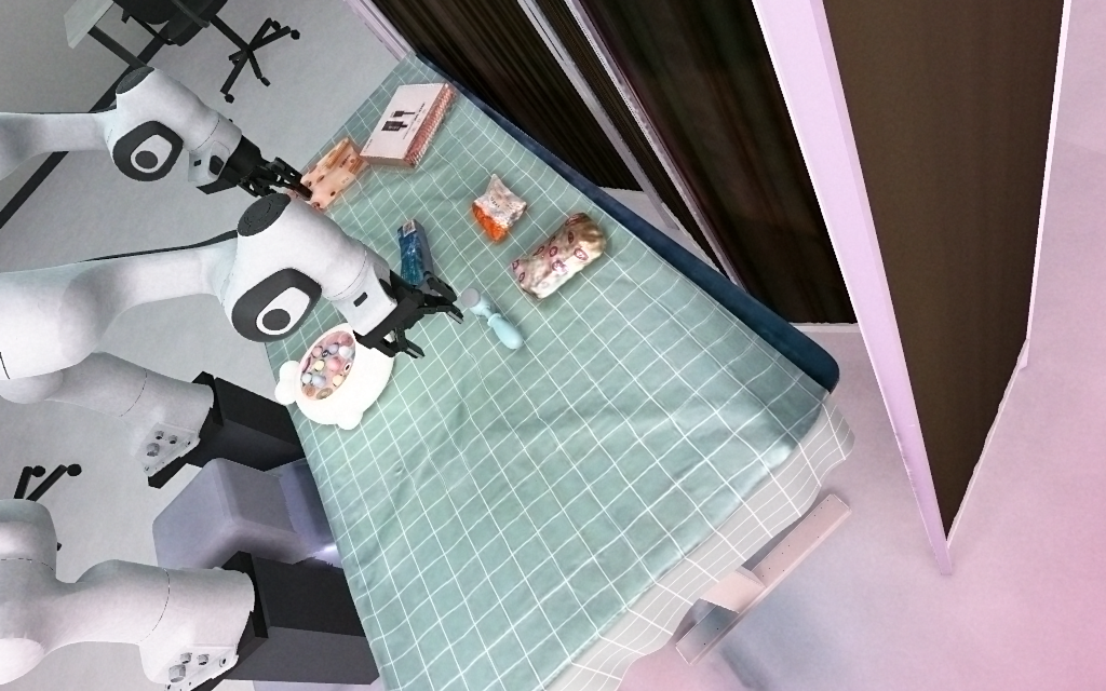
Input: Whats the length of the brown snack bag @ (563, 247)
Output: 157 millimetres
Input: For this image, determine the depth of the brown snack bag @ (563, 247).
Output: 1045 millimetres
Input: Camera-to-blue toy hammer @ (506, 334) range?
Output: 1042 millimetres
